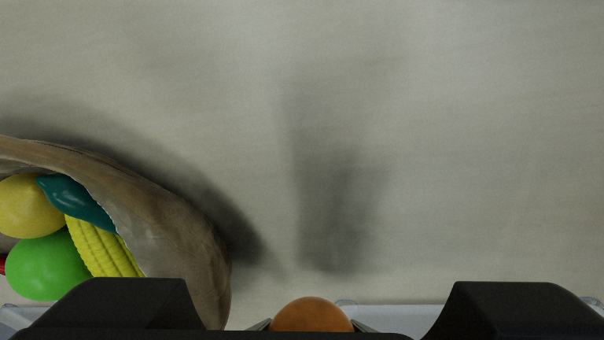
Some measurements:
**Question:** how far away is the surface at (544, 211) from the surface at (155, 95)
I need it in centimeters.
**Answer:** about 18.3 centimetres

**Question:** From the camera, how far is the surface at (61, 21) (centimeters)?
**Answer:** about 9.8 centimetres

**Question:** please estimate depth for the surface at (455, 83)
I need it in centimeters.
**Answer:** about 9.2 centimetres

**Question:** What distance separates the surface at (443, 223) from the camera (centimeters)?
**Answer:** about 13.1 centimetres

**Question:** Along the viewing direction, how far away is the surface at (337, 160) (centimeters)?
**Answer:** about 11.8 centimetres

